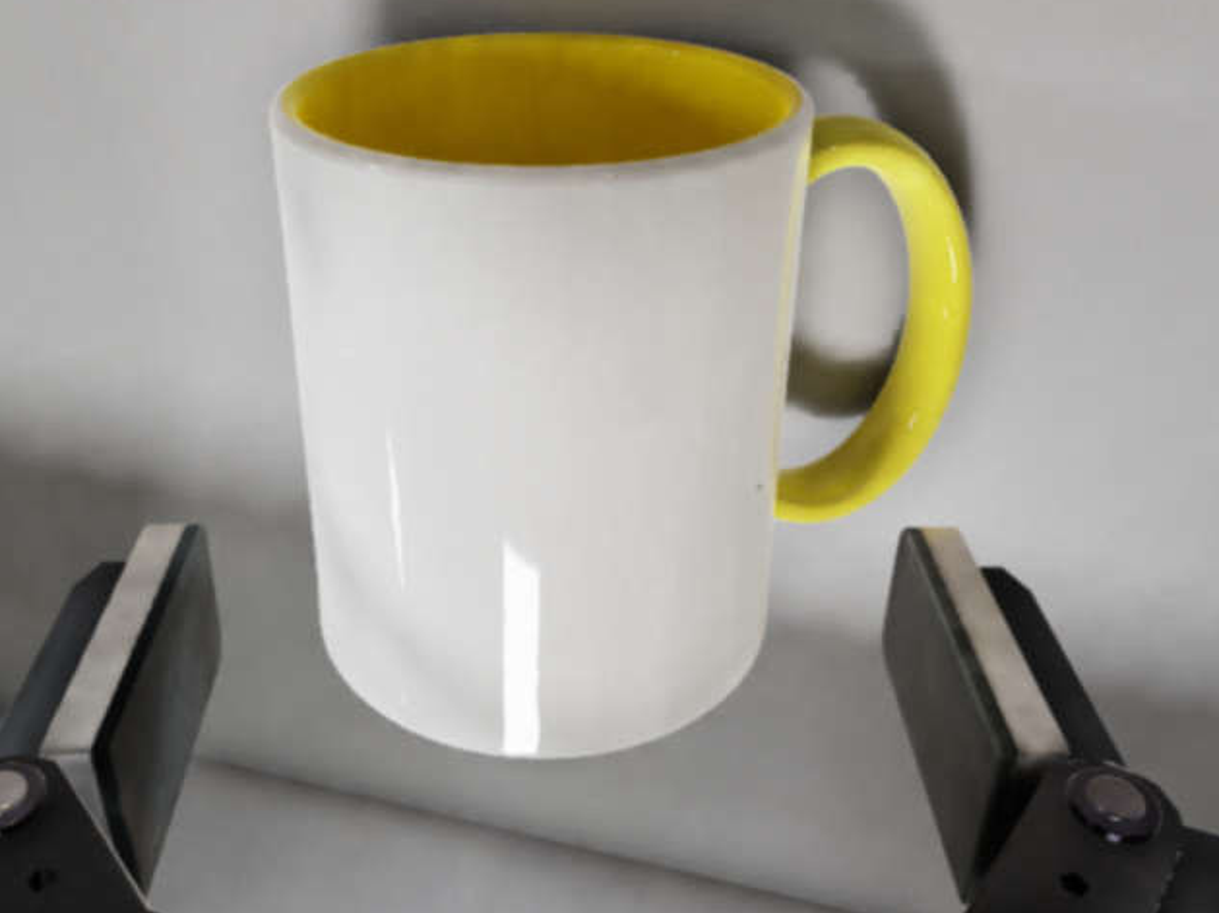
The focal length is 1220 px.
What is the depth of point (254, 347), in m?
0.26
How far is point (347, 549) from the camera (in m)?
0.19
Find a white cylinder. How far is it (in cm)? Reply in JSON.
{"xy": [506, 520], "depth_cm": 17.2}
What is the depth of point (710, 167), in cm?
15.5
